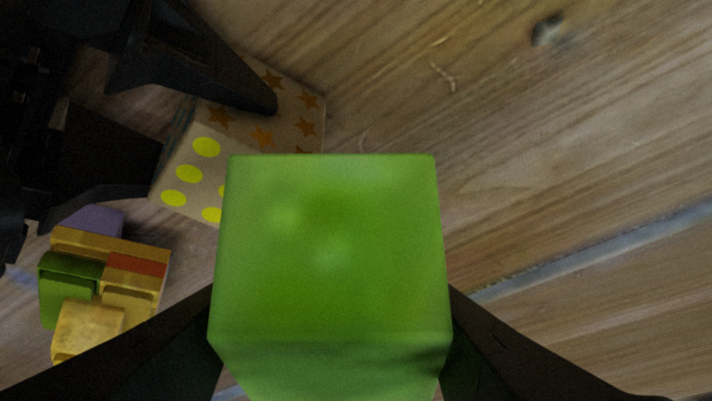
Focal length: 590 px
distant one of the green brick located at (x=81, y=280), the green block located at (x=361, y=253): The green brick
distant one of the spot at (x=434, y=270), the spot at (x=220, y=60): The spot at (x=220, y=60)
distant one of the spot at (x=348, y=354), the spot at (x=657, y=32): The spot at (x=657, y=32)
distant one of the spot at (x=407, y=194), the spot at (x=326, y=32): The spot at (x=326, y=32)
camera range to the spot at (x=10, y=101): 0.235 metres
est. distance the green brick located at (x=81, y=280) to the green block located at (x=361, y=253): 0.237 metres
